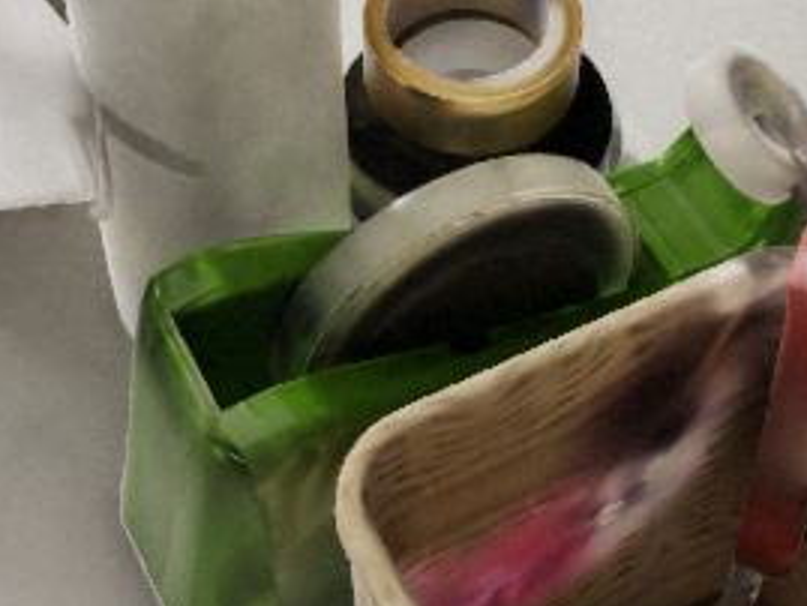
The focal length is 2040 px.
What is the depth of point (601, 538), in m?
0.495
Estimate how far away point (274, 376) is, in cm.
52.8
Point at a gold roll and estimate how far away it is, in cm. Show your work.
Position in the image: (403, 103)
Edges: (363, 46), (581, 46)
Span in the image = 581 - 363 = 218 px
Physical span ~ 6.3 cm
Depth = focal length * physical span / span in the image = 2040 * 6.3 / 218 = 59.0 cm
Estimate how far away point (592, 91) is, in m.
0.613
